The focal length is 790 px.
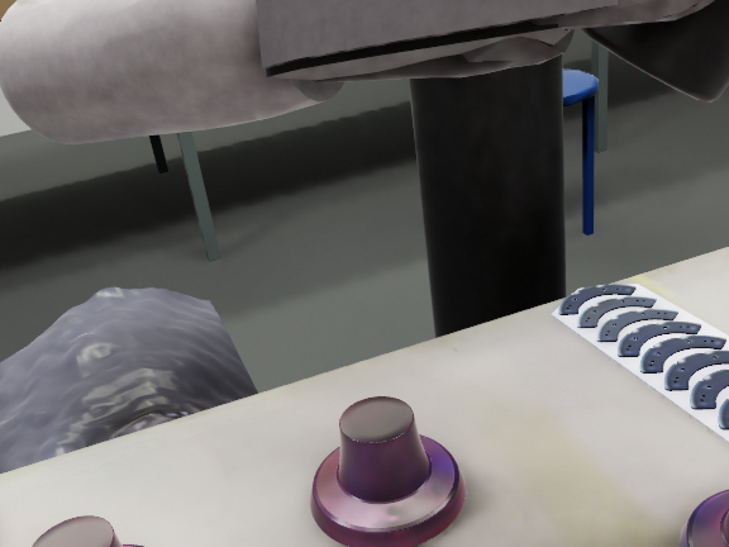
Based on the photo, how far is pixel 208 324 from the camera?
0.71m

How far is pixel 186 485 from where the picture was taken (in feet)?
1.39

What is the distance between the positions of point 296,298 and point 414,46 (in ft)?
6.24

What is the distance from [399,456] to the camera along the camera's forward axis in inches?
14.55

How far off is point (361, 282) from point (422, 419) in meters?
1.75

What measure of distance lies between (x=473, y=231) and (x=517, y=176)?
6.0 cm

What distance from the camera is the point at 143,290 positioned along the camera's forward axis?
75.6 cm

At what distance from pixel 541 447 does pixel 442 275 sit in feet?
1.06

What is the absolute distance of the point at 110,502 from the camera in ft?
1.38

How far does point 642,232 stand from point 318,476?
6.690ft

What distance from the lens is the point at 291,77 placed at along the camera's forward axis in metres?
0.35

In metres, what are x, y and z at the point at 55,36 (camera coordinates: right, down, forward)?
(-0.156, -0.120, 0.397)

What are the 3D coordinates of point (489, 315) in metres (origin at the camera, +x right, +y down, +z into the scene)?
(0.113, 0.038, 0.718)

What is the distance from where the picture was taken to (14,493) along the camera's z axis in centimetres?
43.7

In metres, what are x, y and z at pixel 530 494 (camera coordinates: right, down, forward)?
(0.081, 0.108, 0.388)

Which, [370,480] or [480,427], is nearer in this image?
[370,480]

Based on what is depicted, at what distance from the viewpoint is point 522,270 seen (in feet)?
2.28

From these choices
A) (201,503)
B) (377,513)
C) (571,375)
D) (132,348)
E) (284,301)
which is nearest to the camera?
(377,513)

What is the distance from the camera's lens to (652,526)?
1.185 feet

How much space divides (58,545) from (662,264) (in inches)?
77.90

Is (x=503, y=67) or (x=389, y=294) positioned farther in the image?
(x=389, y=294)

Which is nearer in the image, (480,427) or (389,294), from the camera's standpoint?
(480,427)

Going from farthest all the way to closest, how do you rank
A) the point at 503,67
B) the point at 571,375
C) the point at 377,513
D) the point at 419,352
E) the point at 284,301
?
the point at 284,301, the point at 419,352, the point at 571,375, the point at 377,513, the point at 503,67
